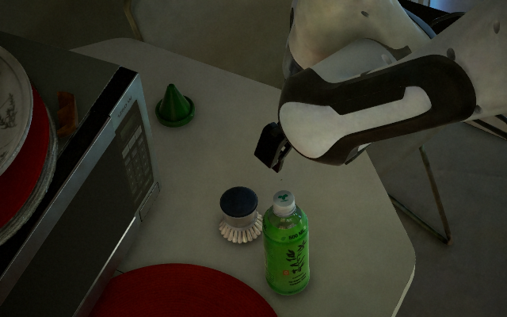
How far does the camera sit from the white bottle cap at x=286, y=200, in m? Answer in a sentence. From the lens, the white bottle cap at x=286, y=200 is about 1.39 m away.
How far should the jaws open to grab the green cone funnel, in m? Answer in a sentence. The green cone funnel is approximately 0.06 m in width.
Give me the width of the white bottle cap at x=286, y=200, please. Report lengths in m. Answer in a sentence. The width across the white bottle cap at x=286, y=200 works out to 0.03 m.
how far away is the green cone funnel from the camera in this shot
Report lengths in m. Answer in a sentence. From the lens, the green cone funnel is about 1.76 m away.
